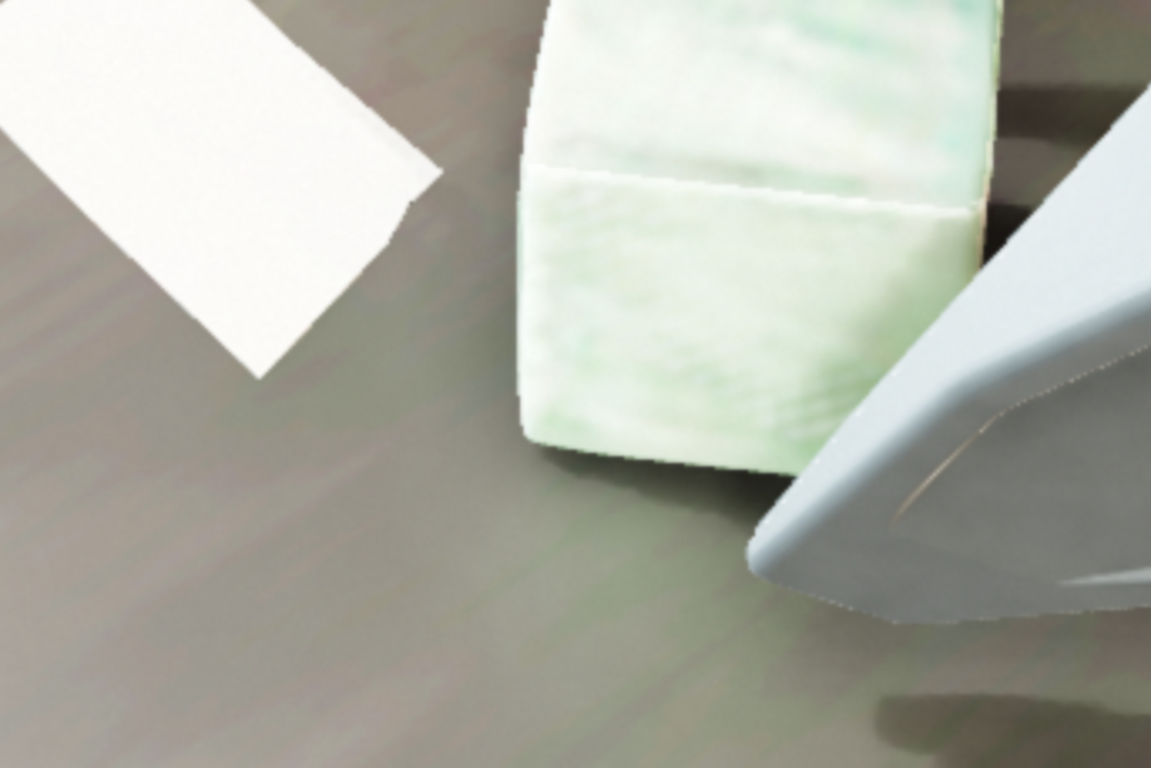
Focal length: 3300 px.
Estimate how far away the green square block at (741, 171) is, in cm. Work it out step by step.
True size ≈ 2.9 cm
Endpoints: (523, 149), (985, 197)
Size in the image = √((985 − 523)² + (197 − 149)²) = 464 px
Depth = focal length × true size / size in the image = 3300 × 2.9 / 464 = 20.6 cm
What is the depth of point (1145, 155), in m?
0.171
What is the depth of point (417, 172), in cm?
24.5
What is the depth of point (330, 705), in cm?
21.2
